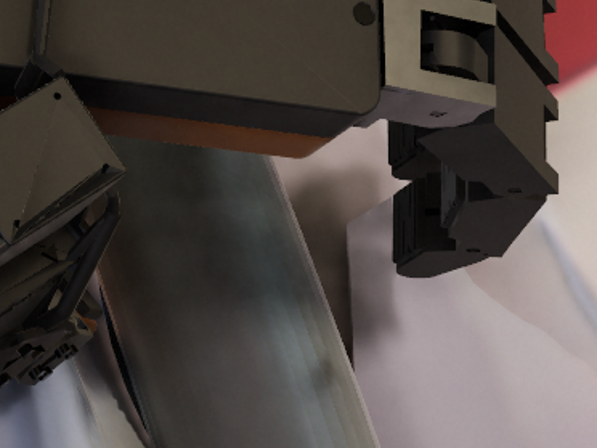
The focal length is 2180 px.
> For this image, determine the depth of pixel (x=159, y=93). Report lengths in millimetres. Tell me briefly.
The distance from the camera to pixel (x=159, y=93) is 460 millimetres.
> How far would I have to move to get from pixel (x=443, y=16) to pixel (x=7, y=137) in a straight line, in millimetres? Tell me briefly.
As the crow flies, pixel (x=443, y=16) to pixel (x=7, y=137) is 114 millimetres.
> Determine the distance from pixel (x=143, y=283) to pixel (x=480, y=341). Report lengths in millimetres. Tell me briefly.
Taking depth into account, pixel (x=143, y=283) and pixel (x=480, y=341) are 102 millimetres apart.
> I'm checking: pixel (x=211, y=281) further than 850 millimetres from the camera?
no
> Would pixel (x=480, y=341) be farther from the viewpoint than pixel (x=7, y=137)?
yes
